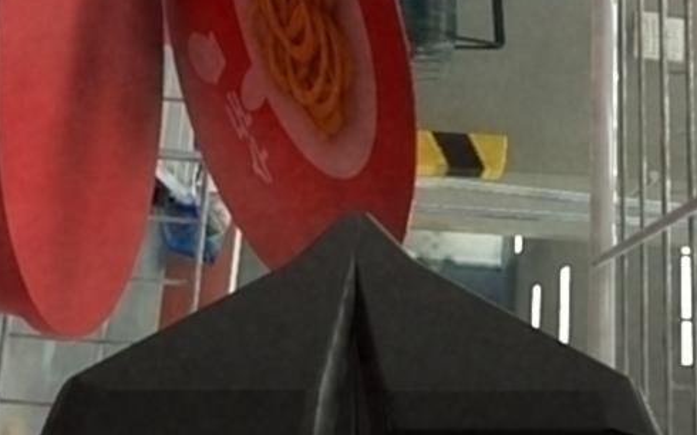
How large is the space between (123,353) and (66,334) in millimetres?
107

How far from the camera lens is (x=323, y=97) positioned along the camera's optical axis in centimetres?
17.2

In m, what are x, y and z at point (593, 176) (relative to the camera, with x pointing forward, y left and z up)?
(0.361, -0.101, 0.017)

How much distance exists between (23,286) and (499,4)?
1657 millimetres

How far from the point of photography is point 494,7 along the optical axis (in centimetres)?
173.0

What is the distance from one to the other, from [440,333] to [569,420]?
17mm

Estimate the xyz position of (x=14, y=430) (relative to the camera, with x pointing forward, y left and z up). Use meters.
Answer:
(1.244, 0.465, -0.296)

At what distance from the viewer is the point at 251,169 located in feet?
0.697

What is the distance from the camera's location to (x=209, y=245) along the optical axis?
200.1cm

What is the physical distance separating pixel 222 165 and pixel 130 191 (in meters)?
0.028

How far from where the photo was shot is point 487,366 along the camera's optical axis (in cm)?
6.7

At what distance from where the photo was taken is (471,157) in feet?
6.801

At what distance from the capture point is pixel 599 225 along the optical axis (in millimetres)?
355

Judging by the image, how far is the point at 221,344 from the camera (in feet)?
0.237

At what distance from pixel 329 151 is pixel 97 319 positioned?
62 millimetres

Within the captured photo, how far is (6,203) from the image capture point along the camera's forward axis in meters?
0.137

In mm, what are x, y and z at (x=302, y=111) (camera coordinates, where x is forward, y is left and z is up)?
(181, 10, 22)
